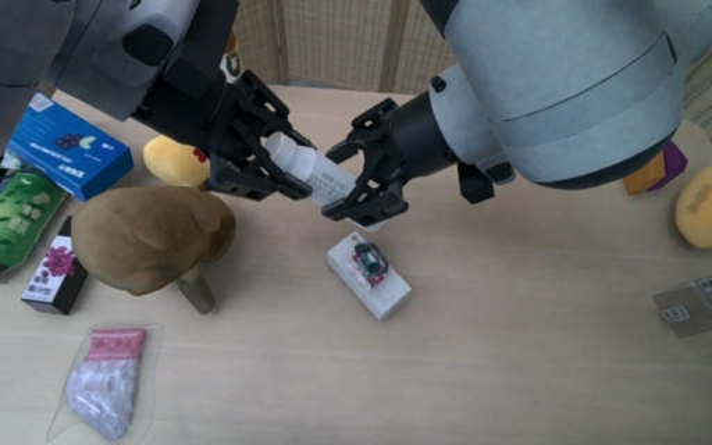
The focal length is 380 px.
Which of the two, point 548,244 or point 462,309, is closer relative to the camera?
point 462,309

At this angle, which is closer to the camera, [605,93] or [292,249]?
[605,93]

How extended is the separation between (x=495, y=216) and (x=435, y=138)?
40.5 centimetres

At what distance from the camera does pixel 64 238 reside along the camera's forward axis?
0.565 meters

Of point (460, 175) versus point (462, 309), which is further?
point (462, 309)

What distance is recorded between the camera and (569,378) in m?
0.556

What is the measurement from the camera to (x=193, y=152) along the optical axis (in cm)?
63.1

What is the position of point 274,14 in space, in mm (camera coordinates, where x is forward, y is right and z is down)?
(1495, -323, -827)

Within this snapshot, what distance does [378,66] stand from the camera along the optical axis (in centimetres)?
166.9

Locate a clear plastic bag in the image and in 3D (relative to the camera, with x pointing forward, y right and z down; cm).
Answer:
(121, 358), at (51.5, -32.1, 18.6)

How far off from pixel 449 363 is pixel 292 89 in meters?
0.620

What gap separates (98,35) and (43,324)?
0.500 meters

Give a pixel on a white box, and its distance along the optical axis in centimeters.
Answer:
(378, 295), 55.3 centimeters

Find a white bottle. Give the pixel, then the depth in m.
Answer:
(330,185), 0.402 m

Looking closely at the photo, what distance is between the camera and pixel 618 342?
1.923 ft

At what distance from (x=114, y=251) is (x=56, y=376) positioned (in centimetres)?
23.7

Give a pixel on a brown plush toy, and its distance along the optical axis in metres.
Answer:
(142, 220), 0.438 metres

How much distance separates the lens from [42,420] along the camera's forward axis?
1.616ft

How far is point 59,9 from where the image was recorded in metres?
0.183

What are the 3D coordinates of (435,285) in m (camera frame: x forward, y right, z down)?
(0.614, 0.131, 0.103)

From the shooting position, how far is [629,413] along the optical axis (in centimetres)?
53.8
